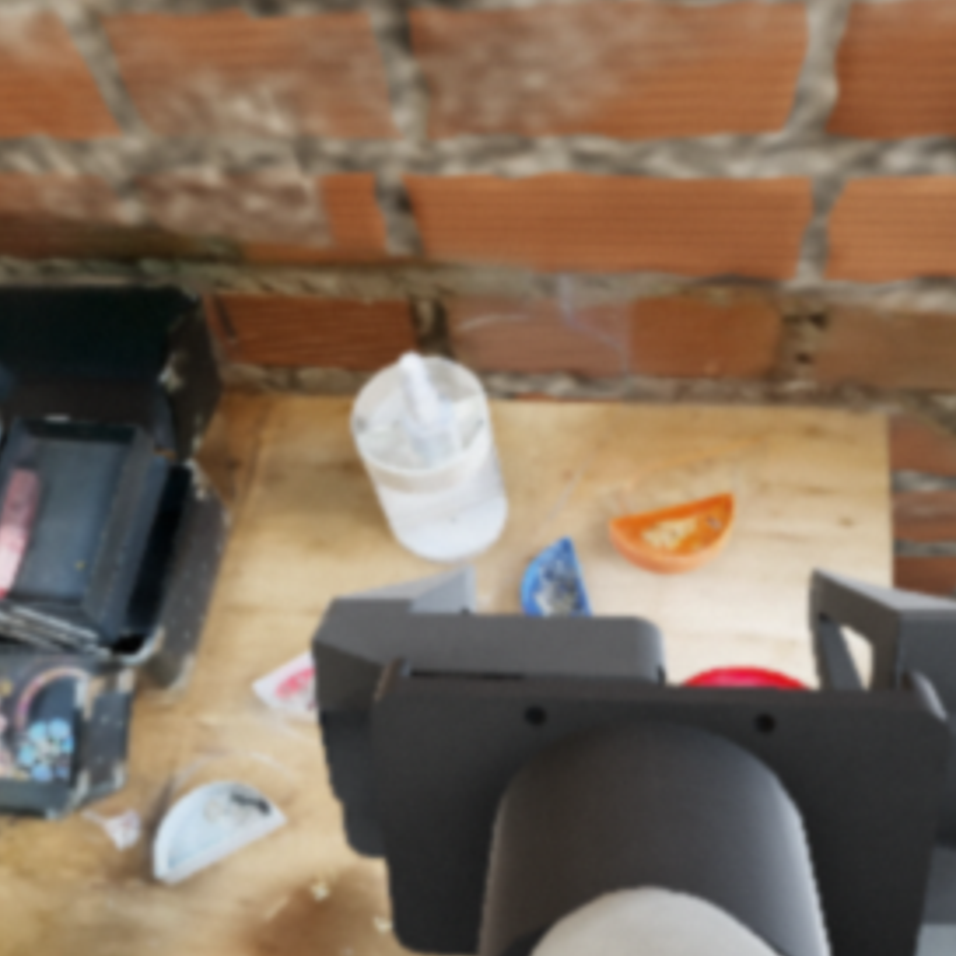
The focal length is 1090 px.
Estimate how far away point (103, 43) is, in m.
0.704
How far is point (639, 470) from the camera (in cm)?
92.4
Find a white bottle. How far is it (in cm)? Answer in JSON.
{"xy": [439, 442], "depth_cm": 76.7}
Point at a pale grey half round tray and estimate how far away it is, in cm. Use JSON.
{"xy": [204, 838], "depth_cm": 82.8}
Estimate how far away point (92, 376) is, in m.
0.935
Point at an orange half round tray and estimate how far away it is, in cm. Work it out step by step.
Position in the image: (723, 513)
Endpoints: (619, 552), (731, 526)
Span in the image = sqrt((731 - 619)^2 + (552 - 526)^2) = 115 px
Physical span: about 9.5 cm
Distance = focal length * physical span / span in the image = 1090 * 9.5 / 115 = 90.0 cm
